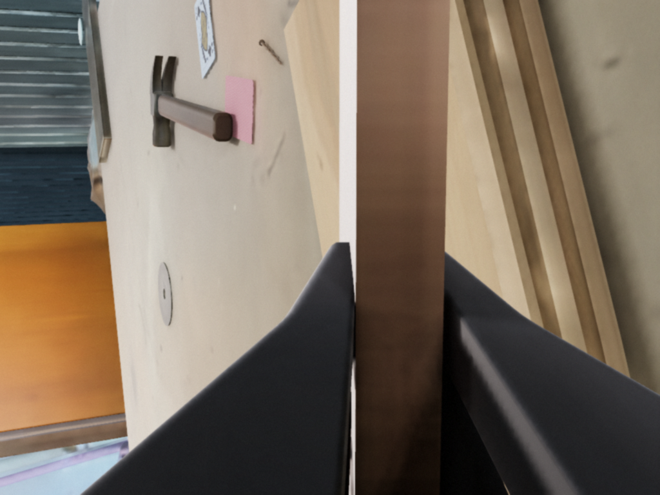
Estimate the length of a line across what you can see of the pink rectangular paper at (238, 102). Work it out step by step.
True size ≈ 5.7 cm
Opposite edges: (238, 139), (239, 77)
Size in the image = √((239 - 238)² + (139 - 77)²) = 62 px
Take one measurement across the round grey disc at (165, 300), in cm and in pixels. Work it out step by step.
True size ≈ 9.4 cm
Opposite edges: (163, 262), (167, 326)
Size in the image = √((167 - 163)² + (326 - 262)²) = 64 px
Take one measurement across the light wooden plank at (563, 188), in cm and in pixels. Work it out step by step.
True size ≈ 1.3 cm
Opposite edges: (549, 192), (583, 184)
Size in the image = √((583 - 549)² + (192 - 184)²) = 35 px
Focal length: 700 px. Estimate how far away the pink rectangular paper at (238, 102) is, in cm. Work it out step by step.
Depth = focal length · true size / size in the image = 700 · 5.7 / 62 = 64.4 cm
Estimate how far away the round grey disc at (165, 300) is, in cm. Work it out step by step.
Depth = focal length · true size / size in the image = 700 · 9.4 / 64 = 102.8 cm
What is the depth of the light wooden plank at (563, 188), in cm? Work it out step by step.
Depth = focal length · true size / size in the image = 700 · 1.3 / 35 = 26.0 cm
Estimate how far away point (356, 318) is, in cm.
8.2
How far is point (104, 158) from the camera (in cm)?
154.4
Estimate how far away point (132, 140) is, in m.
1.234
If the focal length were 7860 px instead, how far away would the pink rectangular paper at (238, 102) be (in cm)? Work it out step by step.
Depth = focal length · true size / size in the image = 7860 · 5.7 / 62 = 722.6 cm
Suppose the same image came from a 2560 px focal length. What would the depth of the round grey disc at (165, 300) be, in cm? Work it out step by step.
Depth = focal length · true size / size in the image = 2560 · 9.4 / 64 = 376.0 cm
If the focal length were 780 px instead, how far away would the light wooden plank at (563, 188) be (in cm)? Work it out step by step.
Depth = focal length · true size / size in the image = 780 · 1.3 / 35 = 29.0 cm
